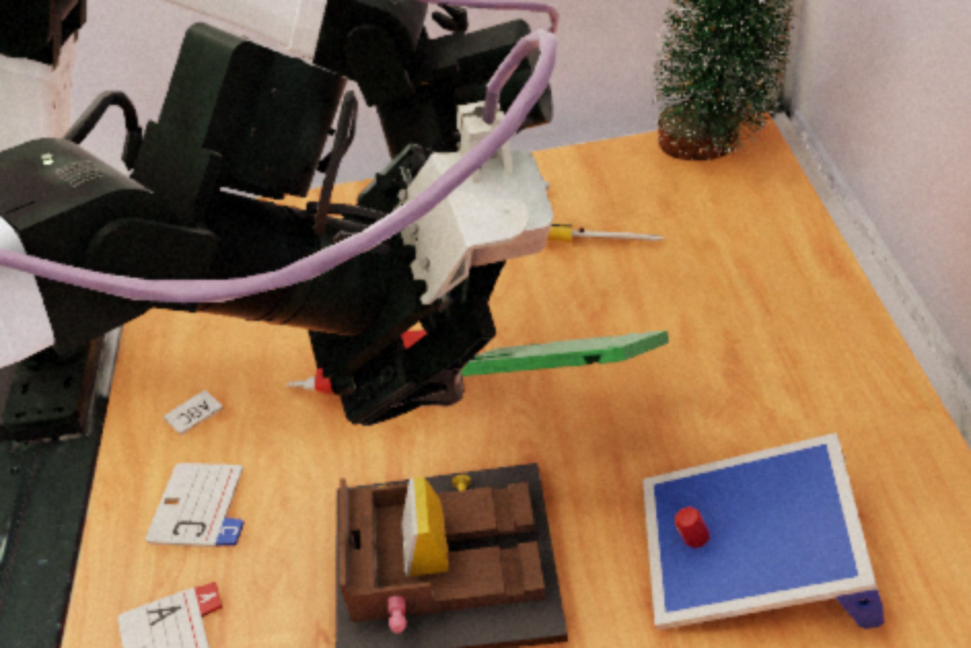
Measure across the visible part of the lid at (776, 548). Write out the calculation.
Physical span ≈ 14.4 cm
Edges: (652, 578), (861, 528)
Apparent span = sqrt((861 - 652)^2 + (578 - 528)^2) = 215 px
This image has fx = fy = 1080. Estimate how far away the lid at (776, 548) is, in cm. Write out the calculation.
Distance = focal length * physical span / apparent span = 1080 * 14.4 / 215 = 72.3 cm
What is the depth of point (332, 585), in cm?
82.5
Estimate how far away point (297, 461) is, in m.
0.922
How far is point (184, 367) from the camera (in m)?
1.034
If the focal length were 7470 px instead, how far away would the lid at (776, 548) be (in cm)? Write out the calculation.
Distance = focal length * physical span / apparent span = 7470 * 14.4 / 215 = 500.3 cm
